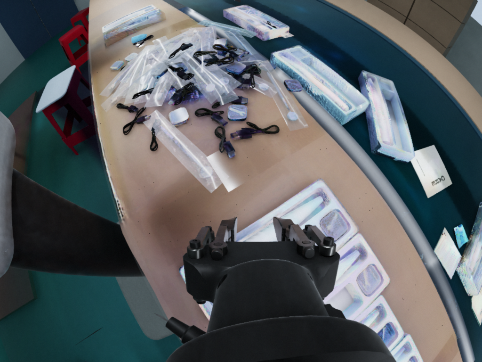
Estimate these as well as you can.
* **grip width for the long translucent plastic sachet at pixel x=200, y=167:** 0.04 m.
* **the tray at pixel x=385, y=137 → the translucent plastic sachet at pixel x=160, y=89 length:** 0.50 m.
